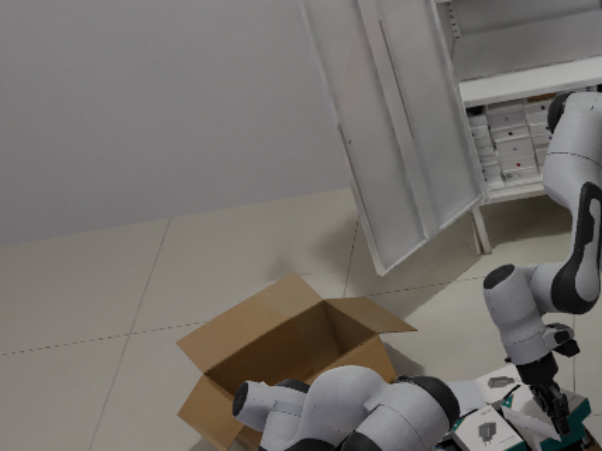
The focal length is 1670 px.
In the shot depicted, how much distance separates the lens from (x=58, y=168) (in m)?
4.926

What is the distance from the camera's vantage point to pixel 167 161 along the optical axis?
4854 millimetres

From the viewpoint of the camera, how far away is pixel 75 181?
494.3 cm

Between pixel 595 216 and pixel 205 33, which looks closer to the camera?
pixel 595 216

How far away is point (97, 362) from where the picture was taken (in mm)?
4427

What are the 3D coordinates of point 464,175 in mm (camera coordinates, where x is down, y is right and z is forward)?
(-125, 407, 4170)

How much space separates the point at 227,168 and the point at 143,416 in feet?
3.100

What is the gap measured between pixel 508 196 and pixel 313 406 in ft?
4.906

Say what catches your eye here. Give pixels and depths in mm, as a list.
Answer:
- small white box [516, 130]: 4153 mm
- white cabinet door [409, 137]: 3999 mm

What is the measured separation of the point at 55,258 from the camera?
4.961 m

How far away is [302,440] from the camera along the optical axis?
290.9 centimetres

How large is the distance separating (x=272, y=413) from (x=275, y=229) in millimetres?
1689

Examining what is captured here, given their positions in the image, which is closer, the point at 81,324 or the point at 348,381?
the point at 348,381

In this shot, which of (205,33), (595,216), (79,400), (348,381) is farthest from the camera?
(205,33)

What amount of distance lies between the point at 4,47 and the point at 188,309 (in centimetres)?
92.5

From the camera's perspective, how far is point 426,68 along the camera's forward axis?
3.995 m

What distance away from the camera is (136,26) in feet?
15.147

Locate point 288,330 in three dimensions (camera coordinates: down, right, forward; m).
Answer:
(0.251, -0.030, 4.002)
